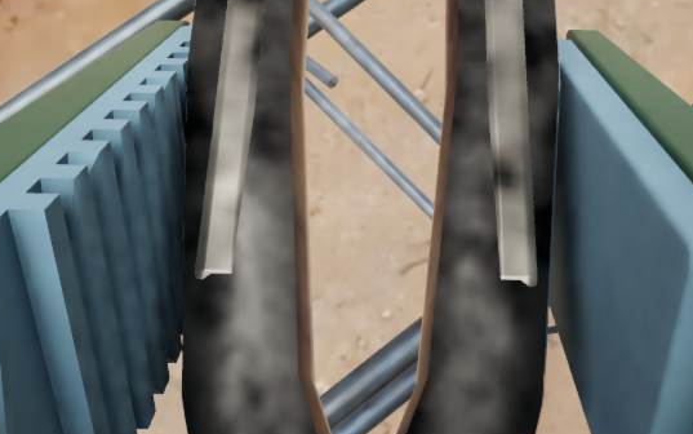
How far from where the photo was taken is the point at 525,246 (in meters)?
0.058

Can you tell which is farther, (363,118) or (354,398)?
(363,118)

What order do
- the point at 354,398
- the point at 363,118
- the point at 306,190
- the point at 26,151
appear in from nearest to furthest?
the point at 26,151, the point at 306,190, the point at 354,398, the point at 363,118

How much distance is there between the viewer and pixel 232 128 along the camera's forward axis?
0.063 metres

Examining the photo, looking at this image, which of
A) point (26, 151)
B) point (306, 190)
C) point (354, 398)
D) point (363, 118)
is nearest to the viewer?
point (26, 151)

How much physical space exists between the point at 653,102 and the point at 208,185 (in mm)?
37

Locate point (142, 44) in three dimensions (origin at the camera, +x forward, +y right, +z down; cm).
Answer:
(7.0, -2.0, -1.7)

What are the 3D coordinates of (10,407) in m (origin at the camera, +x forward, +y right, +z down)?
(0.041, -0.019, 0.011)

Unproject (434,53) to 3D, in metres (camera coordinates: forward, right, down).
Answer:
(0.487, 0.061, -0.113)

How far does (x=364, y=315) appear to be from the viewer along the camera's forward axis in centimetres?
44.3

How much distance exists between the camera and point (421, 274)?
1.468 ft

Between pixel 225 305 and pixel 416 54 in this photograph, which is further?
pixel 416 54

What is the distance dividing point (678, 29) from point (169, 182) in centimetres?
49.5

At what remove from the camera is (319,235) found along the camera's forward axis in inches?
18.15

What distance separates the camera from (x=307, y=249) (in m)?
0.064

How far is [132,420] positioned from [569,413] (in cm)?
40.2

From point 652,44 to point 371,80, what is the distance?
195mm

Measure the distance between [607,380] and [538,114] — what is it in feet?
0.079

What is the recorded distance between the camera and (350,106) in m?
0.485

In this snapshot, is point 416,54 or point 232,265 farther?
point 416,54

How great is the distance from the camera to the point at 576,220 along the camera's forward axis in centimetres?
6.1

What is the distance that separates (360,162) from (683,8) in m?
0.250

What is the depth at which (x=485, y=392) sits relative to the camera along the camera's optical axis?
0.179 ft
